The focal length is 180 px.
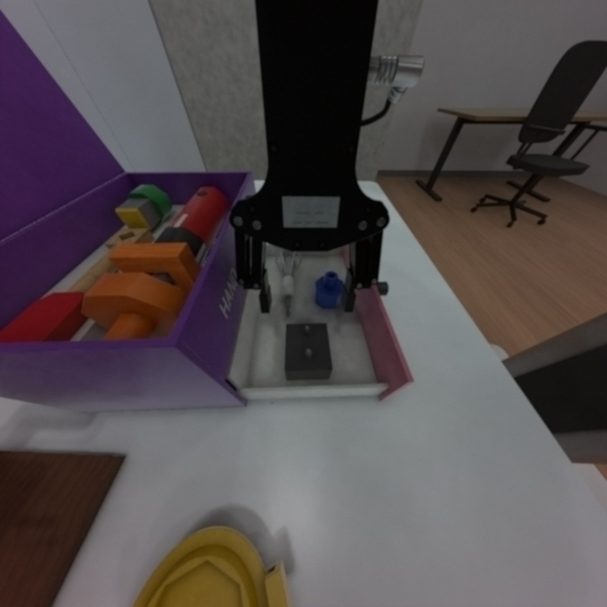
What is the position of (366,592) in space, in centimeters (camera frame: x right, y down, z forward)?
(3.6, 16.6, 10.6)

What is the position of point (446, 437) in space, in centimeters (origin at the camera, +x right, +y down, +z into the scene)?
(11.8, 11.1, 15.1)

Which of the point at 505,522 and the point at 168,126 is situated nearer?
the point at 505,522

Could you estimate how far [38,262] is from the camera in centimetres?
13.1

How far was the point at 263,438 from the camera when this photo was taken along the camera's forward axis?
0.151m

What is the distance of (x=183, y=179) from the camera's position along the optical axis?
8.22 inches

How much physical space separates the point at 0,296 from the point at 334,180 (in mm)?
213

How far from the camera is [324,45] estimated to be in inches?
2.66

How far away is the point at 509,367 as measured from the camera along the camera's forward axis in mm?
372

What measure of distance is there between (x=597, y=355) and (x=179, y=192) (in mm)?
601

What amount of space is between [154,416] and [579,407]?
0.564m

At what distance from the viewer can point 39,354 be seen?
0.073m

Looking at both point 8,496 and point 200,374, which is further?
point 8,496

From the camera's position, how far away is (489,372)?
186mm

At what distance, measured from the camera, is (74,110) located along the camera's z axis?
0.164 meters

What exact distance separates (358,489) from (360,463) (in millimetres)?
15

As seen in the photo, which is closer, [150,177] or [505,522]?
[505,522]
